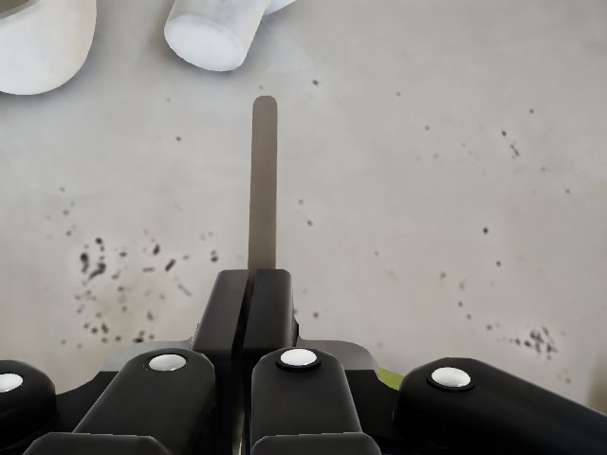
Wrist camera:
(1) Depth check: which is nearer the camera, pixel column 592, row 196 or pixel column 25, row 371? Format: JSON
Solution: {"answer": "pixel column 25, row 371"}
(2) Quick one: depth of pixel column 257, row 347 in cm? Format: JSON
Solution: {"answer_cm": 9}
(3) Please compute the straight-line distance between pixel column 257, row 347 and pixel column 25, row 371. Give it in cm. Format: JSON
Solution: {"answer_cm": 3}
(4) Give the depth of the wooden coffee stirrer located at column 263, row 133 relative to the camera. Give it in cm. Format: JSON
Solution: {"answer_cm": 15}
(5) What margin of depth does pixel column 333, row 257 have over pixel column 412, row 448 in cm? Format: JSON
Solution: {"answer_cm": 13}
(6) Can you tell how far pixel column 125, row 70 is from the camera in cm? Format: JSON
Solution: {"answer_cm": 23}
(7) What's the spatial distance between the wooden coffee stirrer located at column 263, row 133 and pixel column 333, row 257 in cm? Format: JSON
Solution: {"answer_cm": 6}
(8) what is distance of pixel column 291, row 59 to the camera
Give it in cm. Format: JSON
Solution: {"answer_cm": 23}
